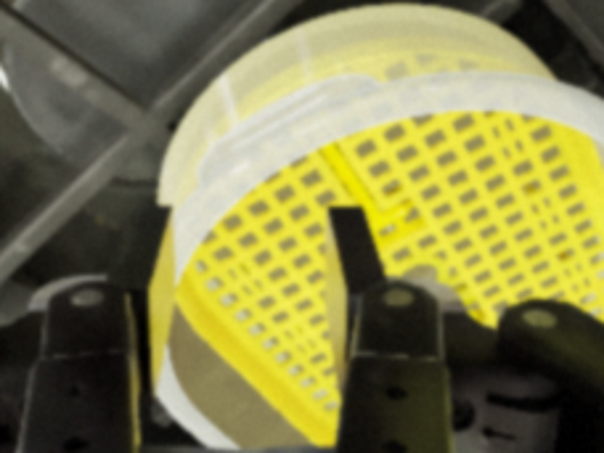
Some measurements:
farther from camera: the yellow strainer insert at pixel (x=242, y=353) or the clear container at pixel (x=298, y=99)? Reply in plain English. Answer: The more distant is the yellow strainer insert.
Calculate the distance from the clear container at pixel (x=298, y=99) to the yellow strainer insert at pixel (x=242, y=353). Measure in cm. Reply in plain English. Answer: approx 15.0 centimetres
How far do you reckon the spot at (x=144, y=369) is from the spot at (x=54, y=422) (cm)? Reply in plain English. Answer: Best guess: 4.8 centimetres.
